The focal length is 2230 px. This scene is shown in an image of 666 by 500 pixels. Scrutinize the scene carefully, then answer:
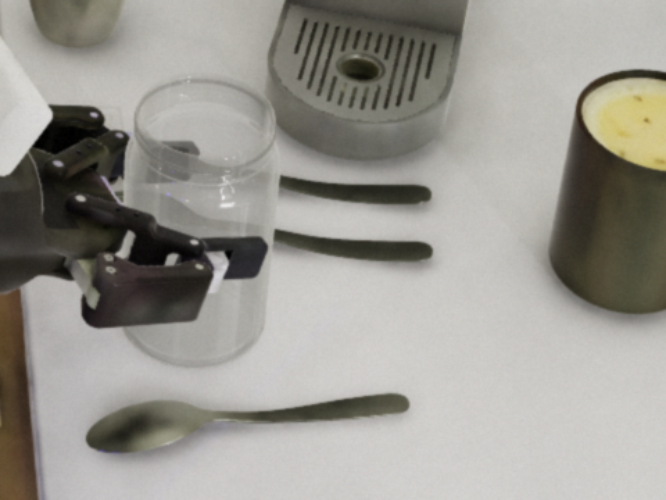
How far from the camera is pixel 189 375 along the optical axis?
1117 millimetres

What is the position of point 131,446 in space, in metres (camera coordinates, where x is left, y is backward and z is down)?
(0.097, -1.068, 0.094)

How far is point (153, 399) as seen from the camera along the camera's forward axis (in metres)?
1.102

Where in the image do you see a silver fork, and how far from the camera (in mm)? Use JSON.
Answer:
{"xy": [322, 247], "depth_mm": 1198}

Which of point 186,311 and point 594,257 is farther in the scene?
point 594,257

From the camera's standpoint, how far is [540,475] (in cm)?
109.4

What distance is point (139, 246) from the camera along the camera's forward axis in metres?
1.037

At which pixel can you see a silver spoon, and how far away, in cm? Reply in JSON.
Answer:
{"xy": [164, 418], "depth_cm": 107.5}

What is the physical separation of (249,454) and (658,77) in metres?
0.305

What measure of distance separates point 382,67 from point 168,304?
31.0 cm

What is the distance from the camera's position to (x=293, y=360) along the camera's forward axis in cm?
113.4

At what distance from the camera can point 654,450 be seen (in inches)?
43.93

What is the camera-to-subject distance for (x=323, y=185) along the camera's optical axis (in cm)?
123.8

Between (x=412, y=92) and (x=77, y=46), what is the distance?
19.9cm

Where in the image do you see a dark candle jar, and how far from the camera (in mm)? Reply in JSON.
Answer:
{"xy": [651, 192], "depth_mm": 1127}

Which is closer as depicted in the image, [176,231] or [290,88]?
[176,231]

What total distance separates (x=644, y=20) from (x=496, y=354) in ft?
1.106

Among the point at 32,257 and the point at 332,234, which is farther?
the point at 332,234

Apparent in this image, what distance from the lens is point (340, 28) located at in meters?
1.306

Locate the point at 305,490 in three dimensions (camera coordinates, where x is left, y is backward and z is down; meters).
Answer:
(0.013, -1.068, 0.115)
